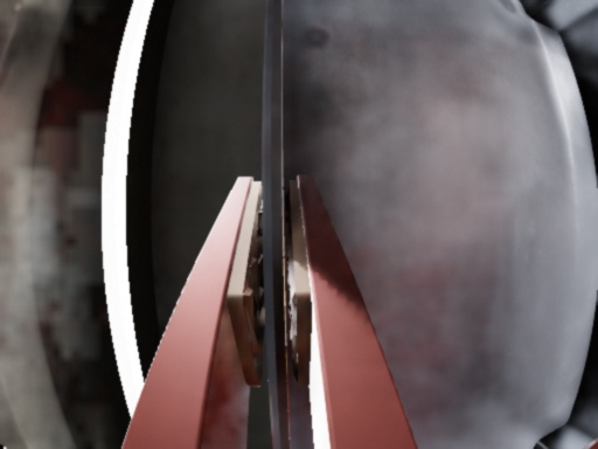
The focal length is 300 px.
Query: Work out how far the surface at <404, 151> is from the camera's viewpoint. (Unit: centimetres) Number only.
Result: 9
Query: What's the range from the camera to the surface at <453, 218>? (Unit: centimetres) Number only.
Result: 9
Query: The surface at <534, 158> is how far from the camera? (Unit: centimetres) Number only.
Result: 9
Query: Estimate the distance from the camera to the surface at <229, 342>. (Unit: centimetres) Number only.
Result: 3
